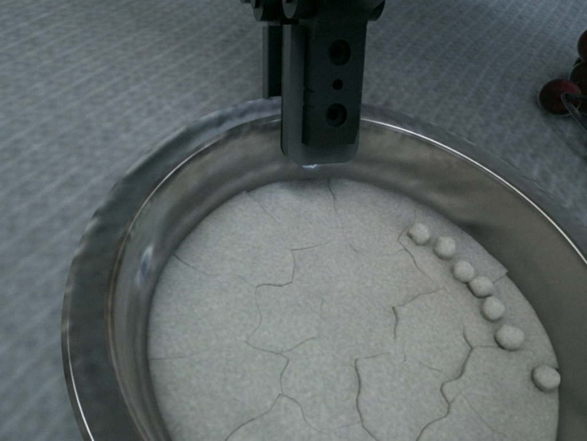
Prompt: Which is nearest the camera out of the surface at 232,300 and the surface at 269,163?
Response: the surface at 232,300

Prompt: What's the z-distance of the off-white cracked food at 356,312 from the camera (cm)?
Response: about 13.7 cm

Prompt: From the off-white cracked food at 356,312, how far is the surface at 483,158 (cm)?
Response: about 6.3 cm

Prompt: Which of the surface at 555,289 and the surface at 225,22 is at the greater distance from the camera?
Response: the surface at 225,22

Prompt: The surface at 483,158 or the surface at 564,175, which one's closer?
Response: the surface at 483,158

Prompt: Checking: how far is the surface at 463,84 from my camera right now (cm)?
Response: about 25.5 cm

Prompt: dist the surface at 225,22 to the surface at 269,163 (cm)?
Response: about 11.5 cm

